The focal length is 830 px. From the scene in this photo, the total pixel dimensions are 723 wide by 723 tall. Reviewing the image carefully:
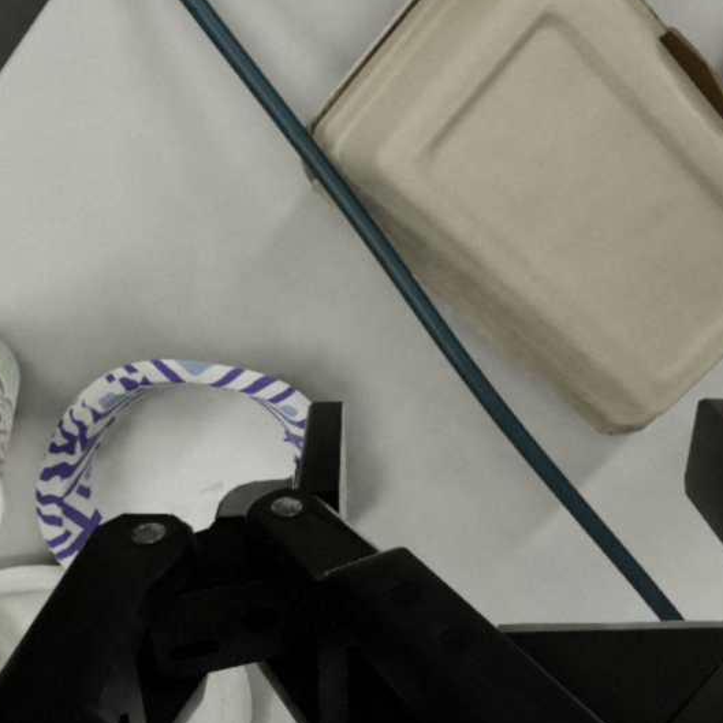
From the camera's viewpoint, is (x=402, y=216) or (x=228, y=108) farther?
(x=228, y=108)

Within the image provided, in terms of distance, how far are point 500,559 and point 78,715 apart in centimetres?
45.7

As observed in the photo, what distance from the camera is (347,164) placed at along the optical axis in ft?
1.120

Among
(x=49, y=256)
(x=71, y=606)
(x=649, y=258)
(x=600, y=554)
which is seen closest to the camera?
(x=71, y=606)

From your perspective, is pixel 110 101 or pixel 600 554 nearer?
pixel 110 101

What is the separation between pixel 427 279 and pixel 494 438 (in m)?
0.133

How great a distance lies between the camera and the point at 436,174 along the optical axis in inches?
13.15

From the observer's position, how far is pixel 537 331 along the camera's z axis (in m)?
0.378

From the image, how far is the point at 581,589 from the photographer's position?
534mm

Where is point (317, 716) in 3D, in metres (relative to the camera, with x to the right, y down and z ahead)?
(-0.006, 0.047, 0.109)

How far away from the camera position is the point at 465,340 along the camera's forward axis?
448mm

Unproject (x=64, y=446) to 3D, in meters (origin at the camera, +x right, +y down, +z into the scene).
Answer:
(-0.143, 0.041, 0.401)

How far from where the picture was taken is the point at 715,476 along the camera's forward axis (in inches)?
5.98

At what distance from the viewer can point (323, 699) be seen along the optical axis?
102mm

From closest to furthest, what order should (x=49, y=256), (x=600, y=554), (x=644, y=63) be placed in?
(x=644, y=63) → (x=49, y=256) → (x=600, y=554)

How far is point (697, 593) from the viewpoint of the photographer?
0.551m

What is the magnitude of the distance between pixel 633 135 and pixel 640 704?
0.298 meters

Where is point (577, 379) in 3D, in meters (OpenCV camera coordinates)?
(0.105, 0.009, 0.402)

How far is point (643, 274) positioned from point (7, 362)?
0.298 m

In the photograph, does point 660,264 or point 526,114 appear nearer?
point 526,114

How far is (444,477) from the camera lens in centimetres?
48.2

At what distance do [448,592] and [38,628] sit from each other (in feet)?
0.151

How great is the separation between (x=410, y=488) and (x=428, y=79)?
0.794 ft
